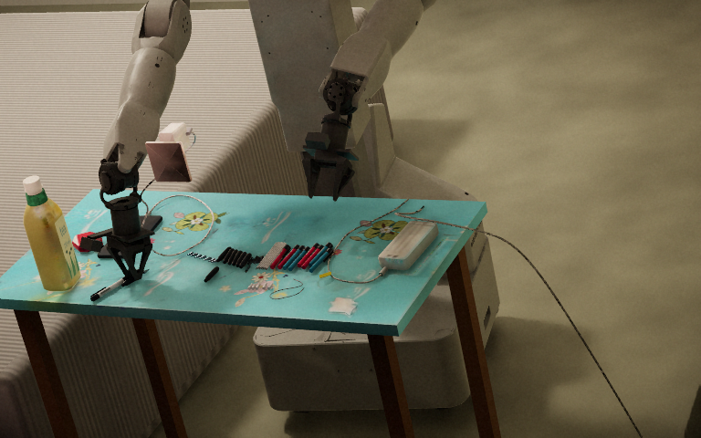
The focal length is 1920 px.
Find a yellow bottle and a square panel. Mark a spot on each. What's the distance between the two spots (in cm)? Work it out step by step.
Yellow bottle: pixel (41, 220), depth ≈ 389.0 cm
Square panel: pixel (163, 167), depth ≈ 362.6 cm
Gap in the image plane ≈ 29.2 cm
Depth gap = 389.0 - 362.6 = 26.4 cm
Distance = √(gap in the image plane² + depth gap²) = √(29.2² + 26.4²) = 39.4 cm
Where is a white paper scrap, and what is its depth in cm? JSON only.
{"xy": [342, 303], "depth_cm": 369.9}
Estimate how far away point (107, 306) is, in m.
3.882
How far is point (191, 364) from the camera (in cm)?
486.3
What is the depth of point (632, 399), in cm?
446.1
